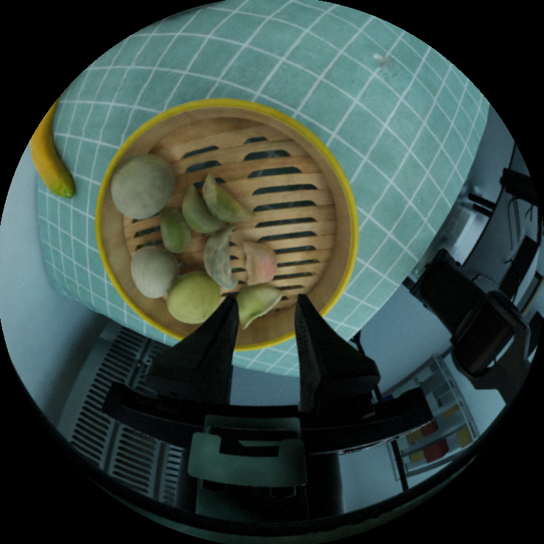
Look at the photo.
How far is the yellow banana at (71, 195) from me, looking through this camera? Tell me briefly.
12.5 centimeters, roughly.
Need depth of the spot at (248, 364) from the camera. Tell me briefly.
31.3 centimeters or so.
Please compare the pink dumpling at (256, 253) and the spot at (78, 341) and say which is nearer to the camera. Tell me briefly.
The pink dumpling at (256, 253) is in front.
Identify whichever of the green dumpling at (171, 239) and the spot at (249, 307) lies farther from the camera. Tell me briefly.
The spot at (249, 307) is deeper.
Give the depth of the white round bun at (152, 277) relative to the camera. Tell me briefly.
Its depth is about 13.2 centimeters.
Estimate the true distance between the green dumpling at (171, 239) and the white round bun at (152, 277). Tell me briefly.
I'd say 3.5 centimeters.
